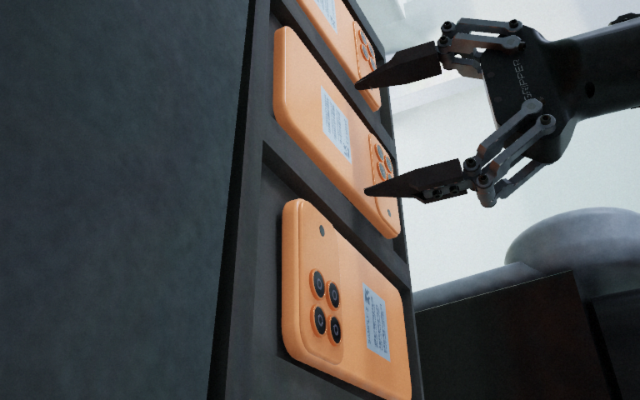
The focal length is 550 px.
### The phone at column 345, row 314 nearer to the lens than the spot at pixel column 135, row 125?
Nope.

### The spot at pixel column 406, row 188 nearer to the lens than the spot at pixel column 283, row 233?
Nope.

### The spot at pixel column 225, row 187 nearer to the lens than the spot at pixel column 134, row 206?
Nope.

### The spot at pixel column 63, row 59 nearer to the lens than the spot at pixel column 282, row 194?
Yep.

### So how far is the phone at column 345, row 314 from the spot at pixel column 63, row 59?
Roughly 0.19 m.

